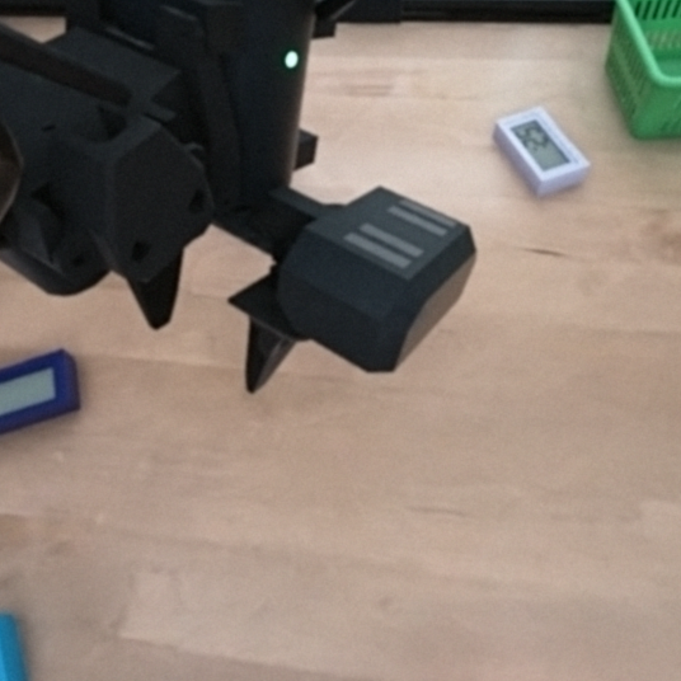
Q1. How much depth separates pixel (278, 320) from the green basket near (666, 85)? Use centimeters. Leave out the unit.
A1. 15.2

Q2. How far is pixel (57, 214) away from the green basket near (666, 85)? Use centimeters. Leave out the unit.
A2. 34.7

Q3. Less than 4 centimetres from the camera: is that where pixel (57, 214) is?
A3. no

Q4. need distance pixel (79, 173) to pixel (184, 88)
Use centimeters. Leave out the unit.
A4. 4.4

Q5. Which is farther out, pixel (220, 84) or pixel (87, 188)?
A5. pixel (220, 84)

